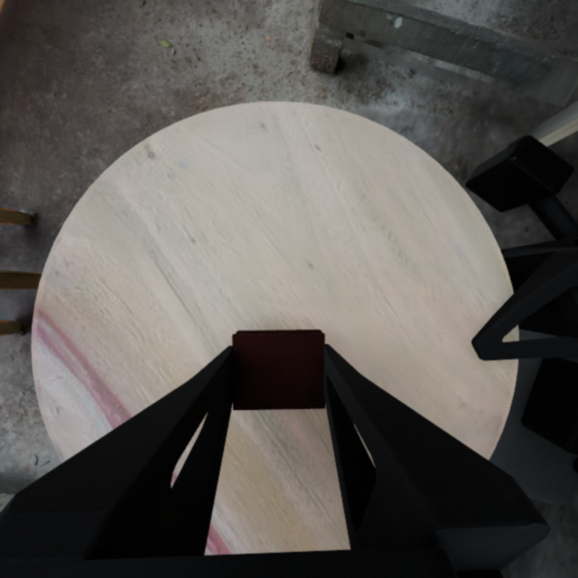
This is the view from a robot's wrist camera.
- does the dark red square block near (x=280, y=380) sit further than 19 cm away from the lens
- Nope
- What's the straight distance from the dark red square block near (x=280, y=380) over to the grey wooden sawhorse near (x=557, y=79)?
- The estimated distance from the grey wooden sawhorse near (x=557, y=79) to the dark red square block near (x=280, y=380) is 90.5 cm.
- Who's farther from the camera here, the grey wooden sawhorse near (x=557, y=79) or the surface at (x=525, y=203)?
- Of the grey wooden sawhorse near (x=557, y=79) and the surface at (x=525, y=203), the more remote from the camera is the grey wooden sawhorse near (x=557, y=79).
